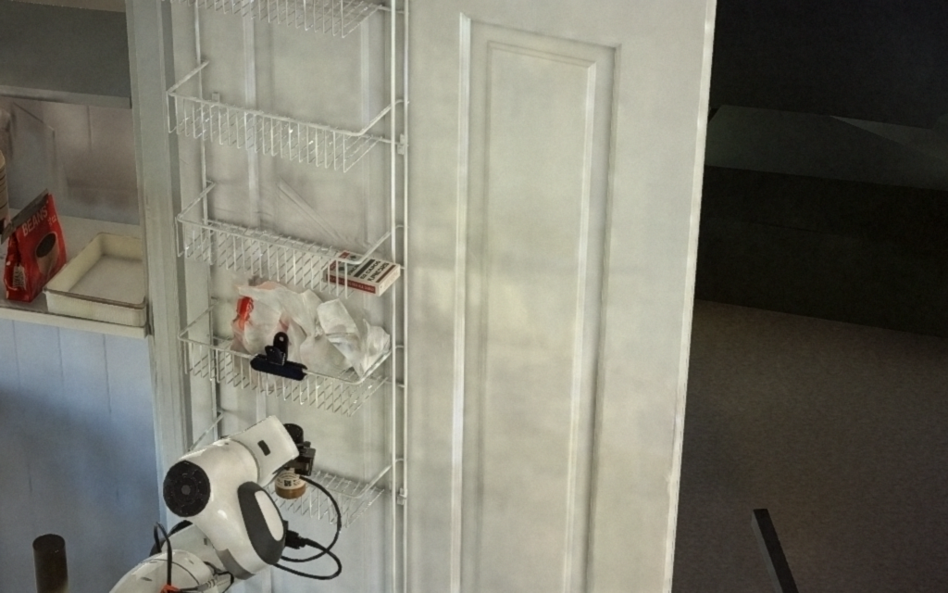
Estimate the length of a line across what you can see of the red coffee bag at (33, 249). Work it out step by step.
True size ≈ 14.8 cm
Edges: (30, 202), (37, 296)
Size in the image = √((37 − 30)² + (296 − 202)²) = 94 px
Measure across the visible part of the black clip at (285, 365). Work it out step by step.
True size ≈ 7.0 cm
Edges: (264, 346), (300, 380)
Size in the image = √((300 − 264)² + (380 − 346)²) = 50 px
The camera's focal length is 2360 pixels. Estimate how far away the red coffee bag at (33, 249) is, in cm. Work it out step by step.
Depth = focal length × true size / size in the image = 2360 × 14.8 / 94 = 371.6 cm
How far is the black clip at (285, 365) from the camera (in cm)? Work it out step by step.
Depth = focal length × true size / size in the image = 2360 × 7.0 / 50 = 330.4 cm
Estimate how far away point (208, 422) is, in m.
3.563
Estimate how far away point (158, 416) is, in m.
3.671
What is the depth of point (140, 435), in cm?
406.2
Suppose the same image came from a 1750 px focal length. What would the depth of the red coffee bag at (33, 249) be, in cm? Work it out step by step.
Depth = focal length × true size / size in the image = 1750 × 14.8 / 94 = 275.5 cm
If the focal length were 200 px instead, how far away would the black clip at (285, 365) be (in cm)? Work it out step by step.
Depth = focal length × true size / size in the image = 200 × 7.0 / 50 = 28.0 cm
